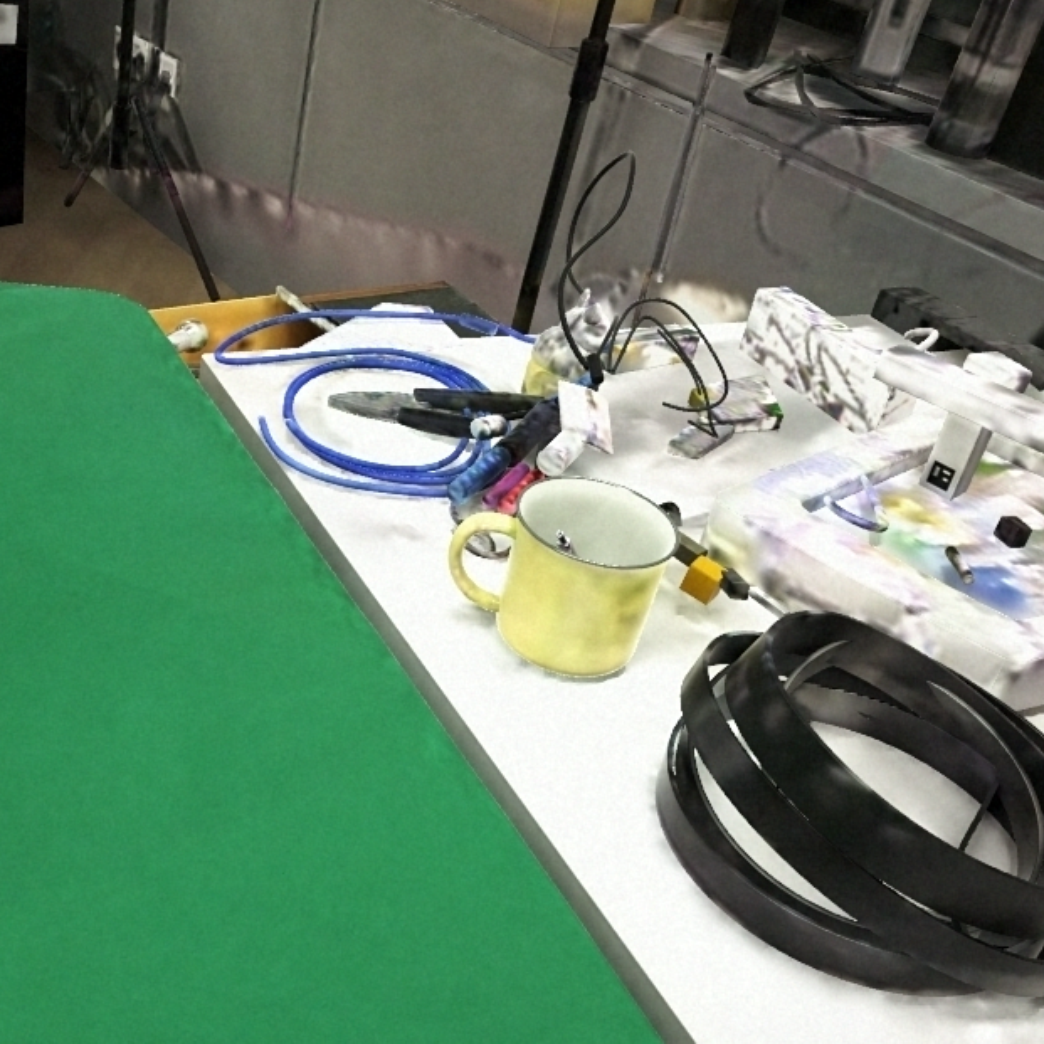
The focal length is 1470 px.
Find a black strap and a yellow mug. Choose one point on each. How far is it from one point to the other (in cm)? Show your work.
Black strap: pixel (777, 928), depth ≈ 69.8 cm
Yellow mug: pixel (558, 602), depth ≈ 83.2 cm
Gap across the image ≈ 16.8 cm
Depth gap = 83.2 - 69.8 = 13.4 cm
Distance = √(gap across the image² + depth gap²) = √(16.8² + 13.4²) = 21.5 cm
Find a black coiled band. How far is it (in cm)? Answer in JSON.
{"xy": [880, 824], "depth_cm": 65.9}
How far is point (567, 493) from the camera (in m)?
0.89
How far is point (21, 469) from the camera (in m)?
0.92
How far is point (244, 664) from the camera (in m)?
0.79
